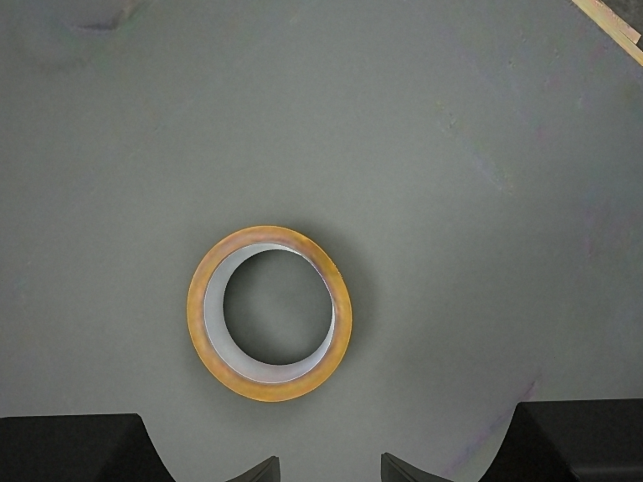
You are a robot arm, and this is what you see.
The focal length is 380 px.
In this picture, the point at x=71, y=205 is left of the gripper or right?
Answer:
left
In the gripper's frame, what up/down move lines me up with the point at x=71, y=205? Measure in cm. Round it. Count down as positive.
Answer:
-6
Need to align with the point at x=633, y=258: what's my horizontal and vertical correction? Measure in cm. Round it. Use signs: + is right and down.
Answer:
21, -3
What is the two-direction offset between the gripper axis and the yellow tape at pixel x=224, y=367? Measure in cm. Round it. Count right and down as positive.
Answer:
-6, 1
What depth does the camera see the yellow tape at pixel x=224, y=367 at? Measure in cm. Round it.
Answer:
21
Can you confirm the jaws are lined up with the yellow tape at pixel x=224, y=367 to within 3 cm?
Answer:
no
